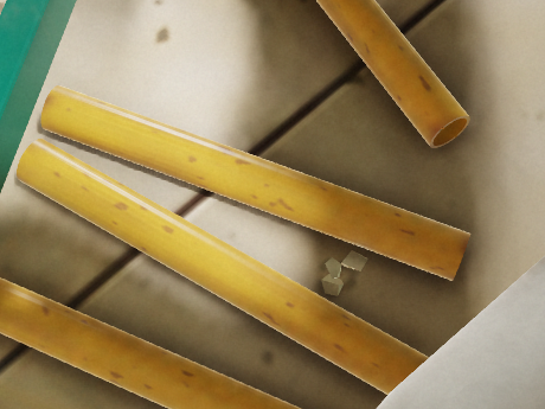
Is point 66,184 further back in the scene than point 530,408?
a) No
b) Yes
Answer: b
how far between point 385,247 and point 530,408
a) 6 cm
b) 22 cm
c) 11 cm
d) 42 cm
Answer: b
Determine whether point 456,379 is positioned farther from the camera than point 385,247.
a) Yes
b) No
Answer: b
Work out how far point 27,5 is from the camera's viewpoint.
a) 13 cm
b) 38 cm
c) 22 cm
Answer: b
